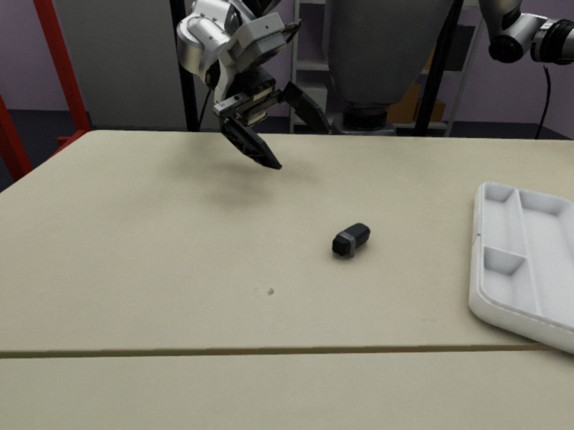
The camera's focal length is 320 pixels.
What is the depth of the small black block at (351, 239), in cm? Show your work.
Physical size ~ 2.2 cm
Edge pixels: (340, 231), (360, 246)
Apparent size = sqrt((360 - 340)**2 + (246 - 231)**2) = 25 px
Distance from the camera = focal length * physical size / apparent size = 320 * 2.2 / 25 = 28.2 cm
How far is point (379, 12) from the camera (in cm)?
50.5
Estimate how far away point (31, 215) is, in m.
0.306
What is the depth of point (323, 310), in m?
0.223
